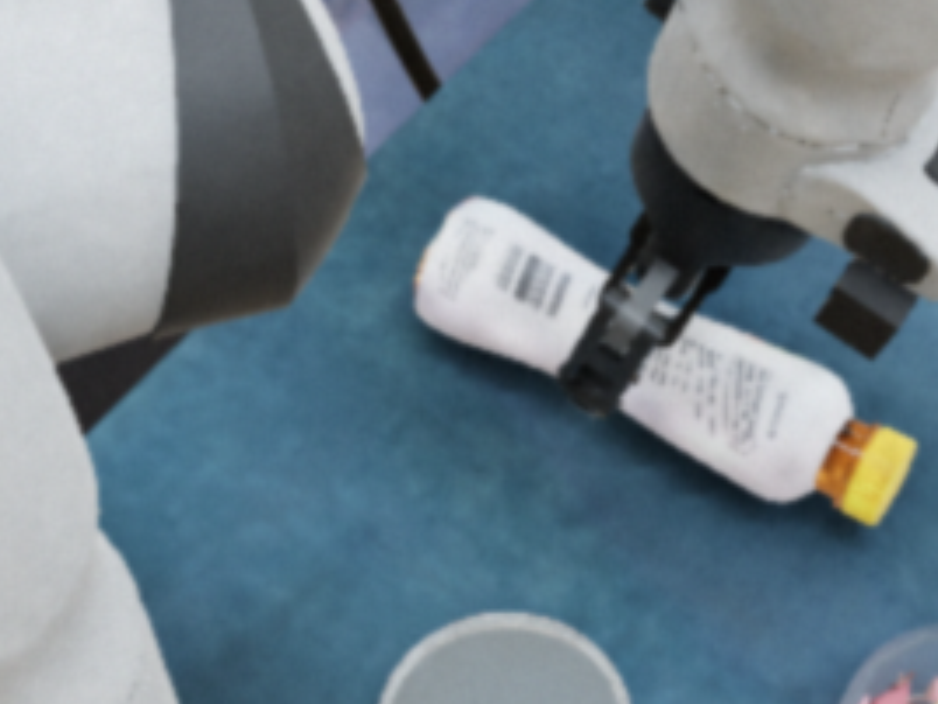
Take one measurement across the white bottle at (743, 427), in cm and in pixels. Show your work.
Real span ~ 5.6 cm
Edges: (720, 472), (784, 350)
Span in pixels = sqrt((784 - 720)**2 + (472 - 350)**2) = 138 px
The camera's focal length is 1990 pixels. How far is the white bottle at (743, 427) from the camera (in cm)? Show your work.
Depth = focal length * real span / span in pixels = 1990 * 5.6 / 138 = 80.8 cm
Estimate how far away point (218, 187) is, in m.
0.41
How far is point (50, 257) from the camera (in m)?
0.41
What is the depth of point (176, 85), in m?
0.41
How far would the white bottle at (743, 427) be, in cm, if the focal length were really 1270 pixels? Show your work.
Depth = focal length * real span / span in pixels = 1270 * 5.6 / 138 = 51.5 cm
